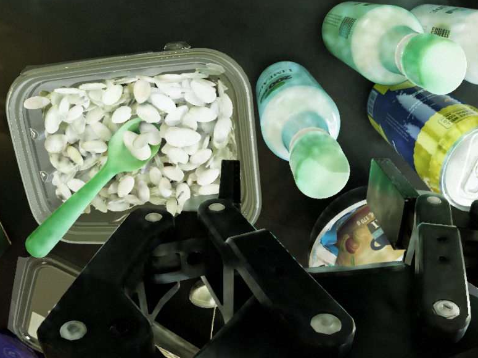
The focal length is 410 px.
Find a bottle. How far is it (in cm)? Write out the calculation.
Position in the image: (286, 93)
Endpoints: (259, 122), (326, 92)
Size in the image = √((326 - 259)² + (122 - 92)²) = 73 px
True size ≈ 4.2 cm
Distance = focal length × true size / size in the image = 410 × 4.2 / 73 = 23.6 cm
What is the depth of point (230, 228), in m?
0.11
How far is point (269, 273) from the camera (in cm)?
8.4
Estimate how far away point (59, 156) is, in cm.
31.1
